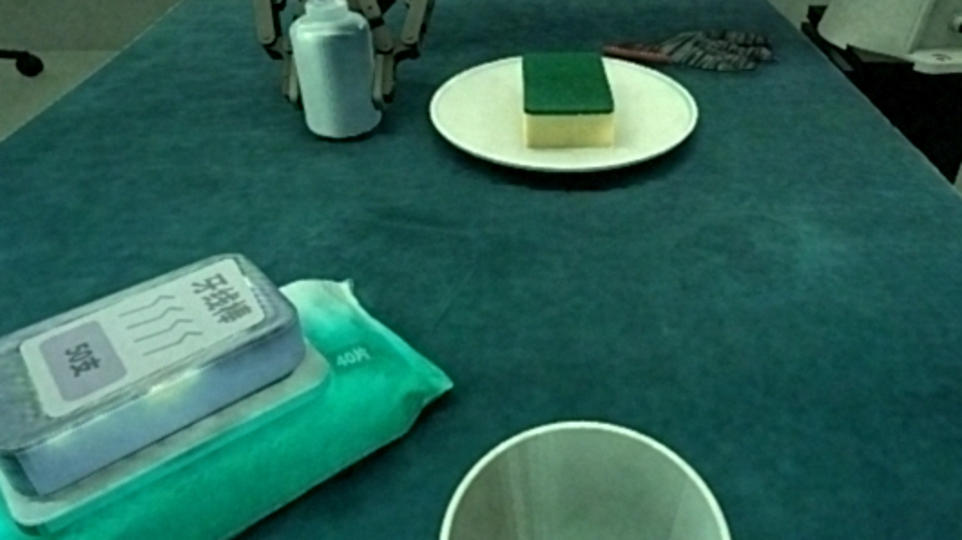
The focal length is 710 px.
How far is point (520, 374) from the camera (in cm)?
33.0
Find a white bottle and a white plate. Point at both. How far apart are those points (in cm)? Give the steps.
White bottle: pixel (321, 62), depth ≈ 48.6 cm
White plate: pixel (663, 107), depth ≈ 55.6 cm
Difference across the image ≈ 24.7 cm
Depth difference = 55.6 - 48.6 = 7.0 cm
Straight-line distance = sqrt(difference across the image^2 + depth difference^2) = sqrt(24.7^2 + 7.0^2) = 25.7 cm
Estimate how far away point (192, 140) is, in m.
0.52
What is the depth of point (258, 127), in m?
0.54
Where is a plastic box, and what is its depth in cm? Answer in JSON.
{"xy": [73, 466], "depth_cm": 22.2}
